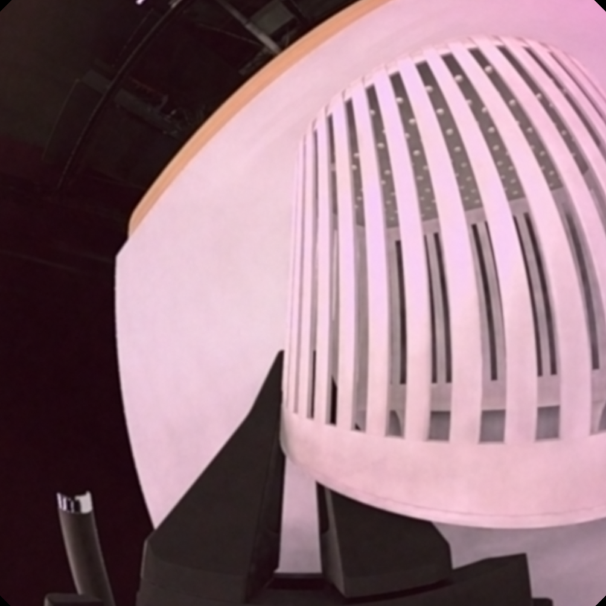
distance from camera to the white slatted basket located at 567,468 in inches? 0.8 inches
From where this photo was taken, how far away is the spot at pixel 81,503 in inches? 3.4 inches
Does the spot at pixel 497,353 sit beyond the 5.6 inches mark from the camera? No
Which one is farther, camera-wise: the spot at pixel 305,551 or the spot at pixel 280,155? The spot at pixel 280,155
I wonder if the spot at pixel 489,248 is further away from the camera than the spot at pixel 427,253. No
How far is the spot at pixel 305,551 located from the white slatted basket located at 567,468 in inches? 7.7 inches
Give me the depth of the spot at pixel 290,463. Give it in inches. 6.5 inches
